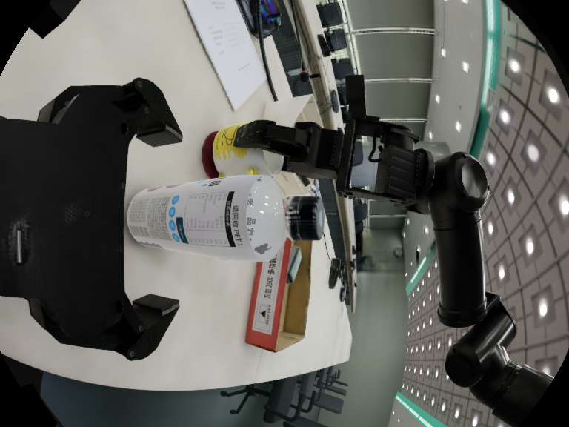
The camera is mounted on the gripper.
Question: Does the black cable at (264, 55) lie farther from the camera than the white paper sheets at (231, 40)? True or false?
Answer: True.

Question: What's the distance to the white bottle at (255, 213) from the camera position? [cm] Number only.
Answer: 13.3

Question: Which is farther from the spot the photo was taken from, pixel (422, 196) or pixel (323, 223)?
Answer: pixel (422, 196)

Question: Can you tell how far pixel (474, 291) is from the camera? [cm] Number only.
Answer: 19.6

